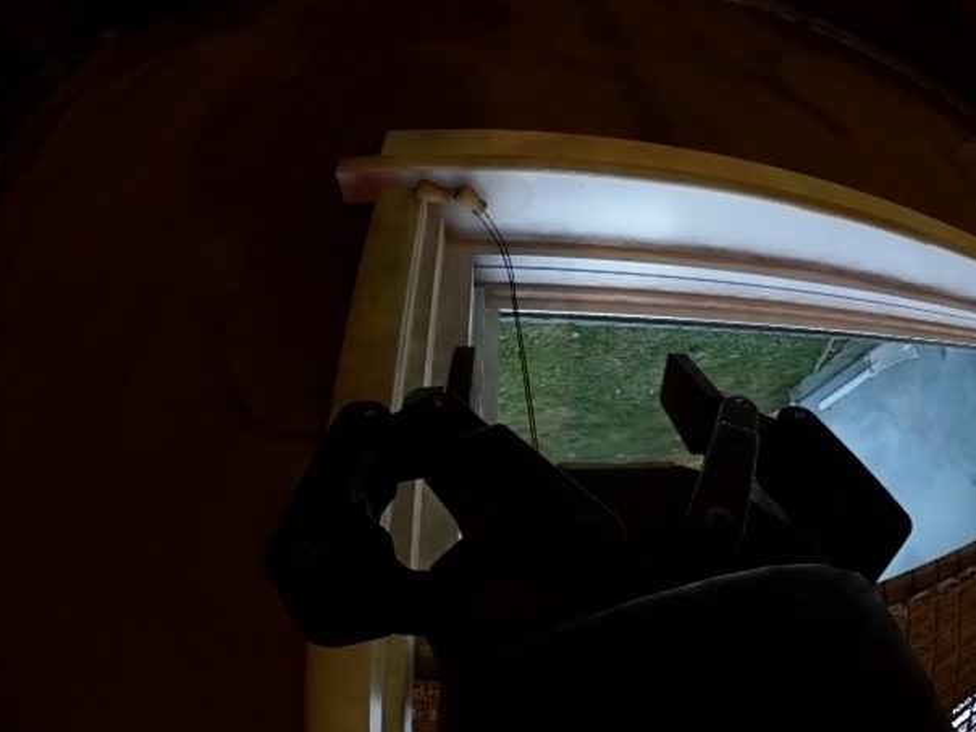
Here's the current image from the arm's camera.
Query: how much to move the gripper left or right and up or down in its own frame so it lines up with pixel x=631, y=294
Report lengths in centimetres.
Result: Right by 11.6 centimetres, down by 5.6 centimetres
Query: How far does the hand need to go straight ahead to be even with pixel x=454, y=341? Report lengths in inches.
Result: About 7.6 inches
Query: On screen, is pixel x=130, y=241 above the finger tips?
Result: Yes
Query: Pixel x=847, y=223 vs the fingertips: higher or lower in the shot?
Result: Higher
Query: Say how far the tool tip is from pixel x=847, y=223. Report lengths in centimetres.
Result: About 41.8 centimetres
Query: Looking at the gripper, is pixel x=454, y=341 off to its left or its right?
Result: Left
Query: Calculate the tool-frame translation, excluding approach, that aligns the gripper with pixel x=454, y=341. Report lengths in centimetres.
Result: Left by 6.1 centimetres, down by 7.3 centimetres
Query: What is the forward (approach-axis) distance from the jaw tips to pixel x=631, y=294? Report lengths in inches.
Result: About 11.3 inches
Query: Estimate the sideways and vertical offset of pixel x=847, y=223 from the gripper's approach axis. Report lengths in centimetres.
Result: Right by 34.6 centimetres, up by 5.6 centimetres
